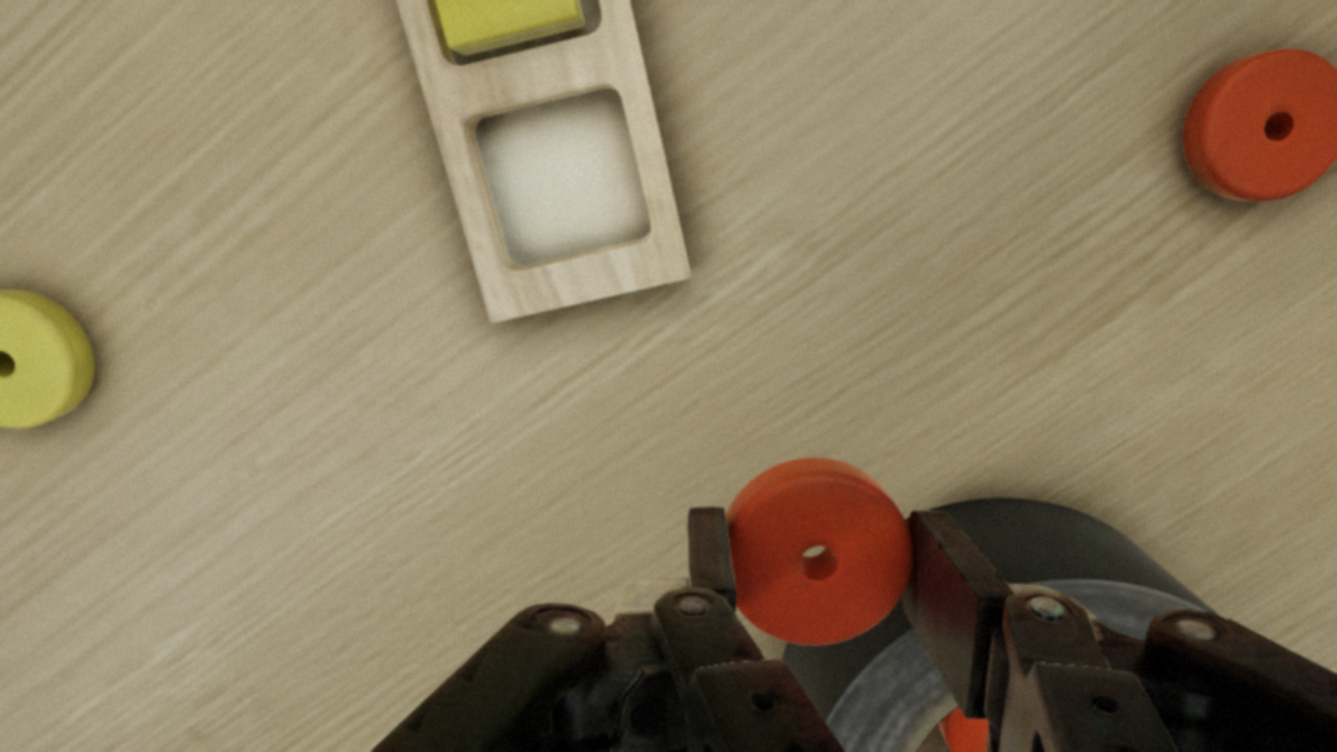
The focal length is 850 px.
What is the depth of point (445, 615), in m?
0.26
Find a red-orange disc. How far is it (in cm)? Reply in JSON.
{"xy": [834, 590], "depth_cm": 16.5}
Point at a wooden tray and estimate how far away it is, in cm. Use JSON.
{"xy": [545, 106], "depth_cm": 21.7}
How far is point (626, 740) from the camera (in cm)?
11.8
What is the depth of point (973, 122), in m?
0.22
